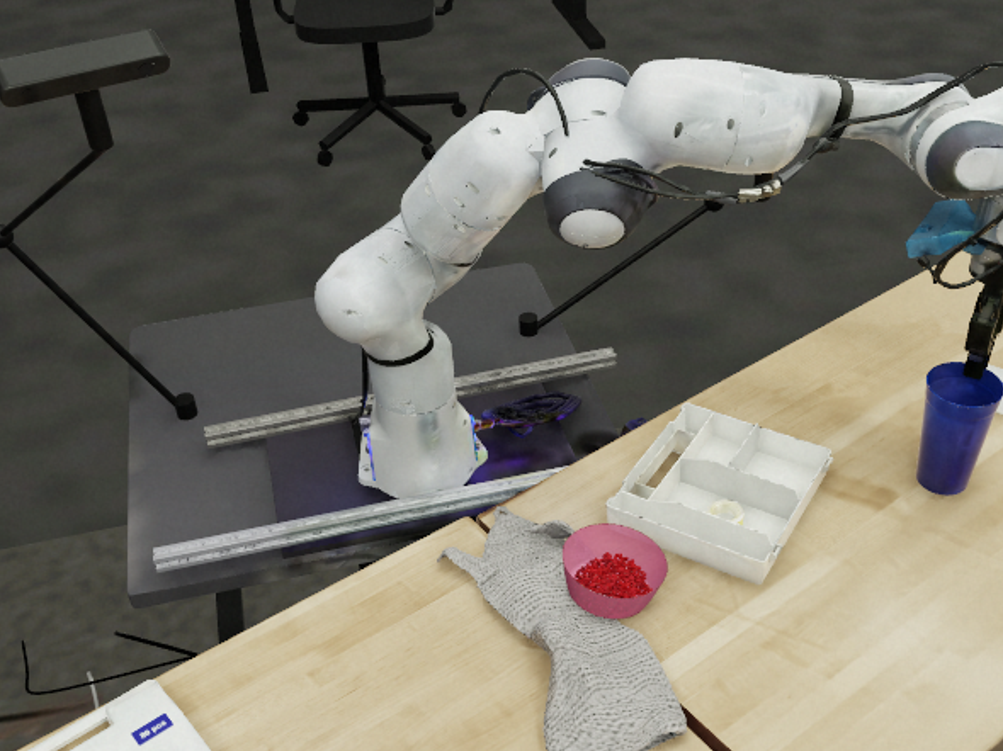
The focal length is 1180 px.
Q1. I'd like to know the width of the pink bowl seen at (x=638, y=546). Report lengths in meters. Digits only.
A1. 0.12

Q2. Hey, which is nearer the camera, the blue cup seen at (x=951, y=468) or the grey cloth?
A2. grey cloth

